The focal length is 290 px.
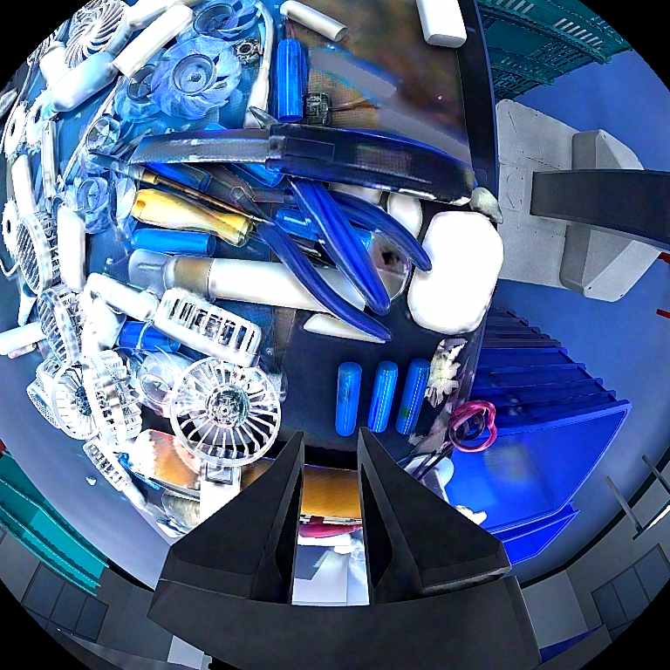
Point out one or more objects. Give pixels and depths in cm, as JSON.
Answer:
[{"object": "jagged white scrap", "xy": [441, 364], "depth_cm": 17.8}, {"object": "blue handled pliers", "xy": [345, 237], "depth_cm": 12.8}, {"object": "white rounded case", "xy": [439, 305], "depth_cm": 15.7}]

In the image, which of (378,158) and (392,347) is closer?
(378,158)

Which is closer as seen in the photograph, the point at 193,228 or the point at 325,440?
the point at 193,228

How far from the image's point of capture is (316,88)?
11.4 cm

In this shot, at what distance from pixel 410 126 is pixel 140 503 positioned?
44.6 cm

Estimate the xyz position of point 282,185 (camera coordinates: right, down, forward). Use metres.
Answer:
(-0.029, -0.081, 0.138)

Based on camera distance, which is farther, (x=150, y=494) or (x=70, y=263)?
(x=150, y=494)

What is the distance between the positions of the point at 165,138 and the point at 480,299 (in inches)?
7.83

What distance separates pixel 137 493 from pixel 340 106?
0.410 meters

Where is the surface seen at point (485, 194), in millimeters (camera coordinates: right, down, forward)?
(85, -79, 132)

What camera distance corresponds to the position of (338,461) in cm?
21.9

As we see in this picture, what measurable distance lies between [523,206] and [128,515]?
42.22 inches

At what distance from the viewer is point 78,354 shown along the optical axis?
150 millimetres

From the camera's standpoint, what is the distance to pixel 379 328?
15.7cm

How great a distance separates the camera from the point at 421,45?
9.8cm

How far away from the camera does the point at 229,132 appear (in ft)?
0.352

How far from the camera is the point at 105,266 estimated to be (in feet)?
0.501

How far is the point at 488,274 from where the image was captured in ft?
0.487
